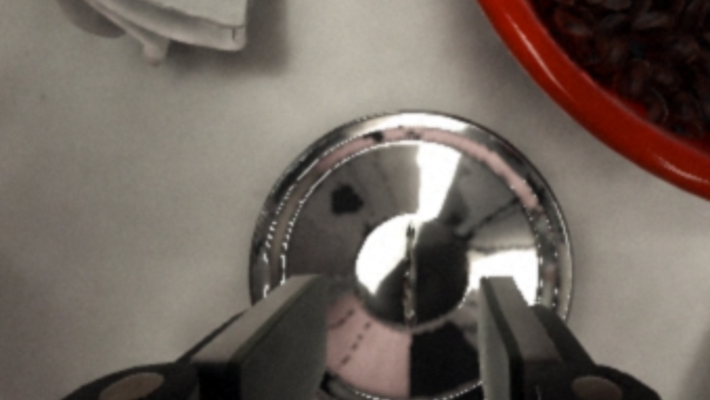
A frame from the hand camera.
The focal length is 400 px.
(1) Who's farther from the camera here, pixel column 3, row 89 or pixel column 480, row 120? Reply in plain English.
Solution: Pixel column 3, row 89 is more distant.
(2) Work out how far pixel column 466, row 243 is from the camera's viewpoint. Round it. Reply in plain English.
Solution: Its depth is about 12cm.
(3) What depth does the camera see pixel column 495, row 164 at? Round it. Reply in plain English.
Solution: The depth is 12cm.
(4) I need to know if pixel column 409, row 55 is closer than 20cm to the camera. Yes or no?
Solution: Yes
(5) How much distance separates the camera from pixel column 248, row 158? Round it. Reply in plain English.
Solution: 13cm, roughly.
